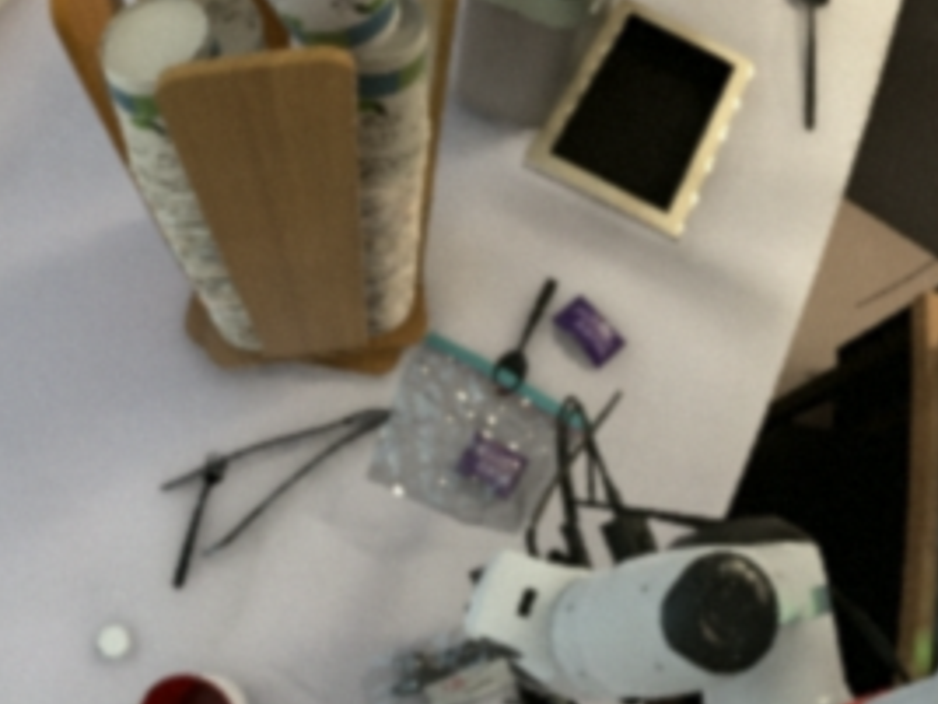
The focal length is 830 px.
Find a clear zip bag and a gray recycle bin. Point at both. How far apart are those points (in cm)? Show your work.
Clear zip bag: pixel (474, 460), depth ≈ 76.0 cm
Gray recycle bin: pixel (540, 26), depth ≈ 69.2 cm
Gap across the image ≈ 40.2 cm
Depth gap = 76.0 - 69.2 = 6.8 cm
Distance = sqrt(gap across the image^2 + depth gap^2) = sqrt(40.2^2 + 6.8^2) = 40.8 cm
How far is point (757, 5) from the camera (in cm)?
96.0
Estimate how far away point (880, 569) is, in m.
1.434
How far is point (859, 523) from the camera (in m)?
1.541
